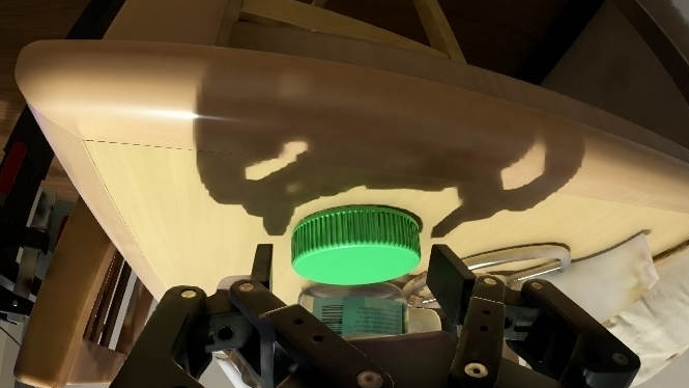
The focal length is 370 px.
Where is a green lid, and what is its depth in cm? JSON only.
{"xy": [337, 260], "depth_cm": 15.6}
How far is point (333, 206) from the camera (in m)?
0.151
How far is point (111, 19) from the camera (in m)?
0.680
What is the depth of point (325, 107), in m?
0.109
